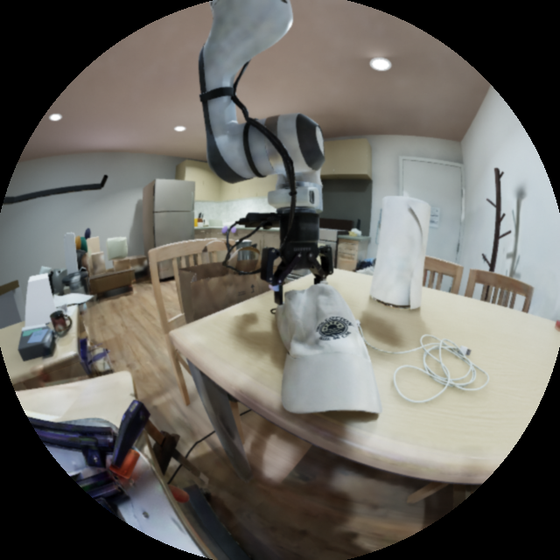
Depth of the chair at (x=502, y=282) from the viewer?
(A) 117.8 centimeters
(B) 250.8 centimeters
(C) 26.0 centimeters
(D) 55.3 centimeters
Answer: (D)
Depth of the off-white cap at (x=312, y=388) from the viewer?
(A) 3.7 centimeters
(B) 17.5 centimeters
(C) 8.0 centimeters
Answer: (B)
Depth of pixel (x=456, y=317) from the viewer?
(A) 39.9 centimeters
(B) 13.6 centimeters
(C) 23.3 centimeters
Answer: (A)
